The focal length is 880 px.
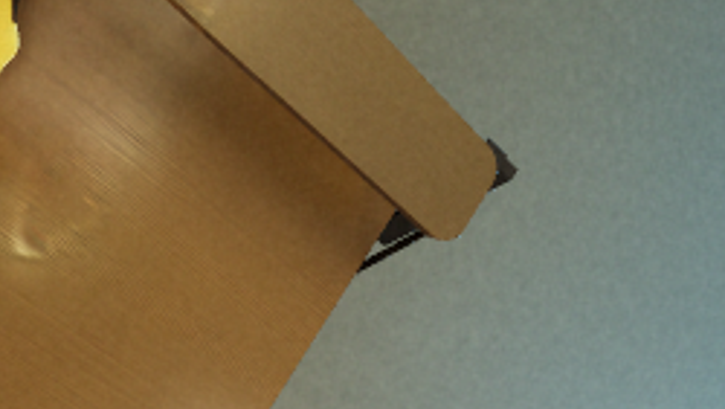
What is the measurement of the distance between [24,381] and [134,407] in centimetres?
11.9

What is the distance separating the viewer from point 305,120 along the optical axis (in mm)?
829

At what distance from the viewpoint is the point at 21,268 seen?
81.5 cm

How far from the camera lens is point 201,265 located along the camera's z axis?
91.7cm

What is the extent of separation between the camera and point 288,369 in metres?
0.981

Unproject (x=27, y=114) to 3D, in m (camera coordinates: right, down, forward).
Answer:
(-0.320, -0.086, 0.810)

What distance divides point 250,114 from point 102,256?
219mm

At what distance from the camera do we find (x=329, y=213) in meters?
0.999

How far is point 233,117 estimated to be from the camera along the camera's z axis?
3.045 feet

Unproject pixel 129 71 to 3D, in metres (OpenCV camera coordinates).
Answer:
(-0.234, -0.134, 0.863)

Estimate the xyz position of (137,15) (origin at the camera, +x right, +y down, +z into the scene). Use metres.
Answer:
(-0.226, -0.190, 0.865)

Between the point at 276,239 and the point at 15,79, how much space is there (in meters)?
0.325

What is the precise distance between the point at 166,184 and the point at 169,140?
0.045m

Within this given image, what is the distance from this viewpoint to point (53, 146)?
0.825 meters

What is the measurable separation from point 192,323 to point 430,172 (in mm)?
292

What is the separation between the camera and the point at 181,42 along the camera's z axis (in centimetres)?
89.2

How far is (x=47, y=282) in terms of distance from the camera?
2.721 feet
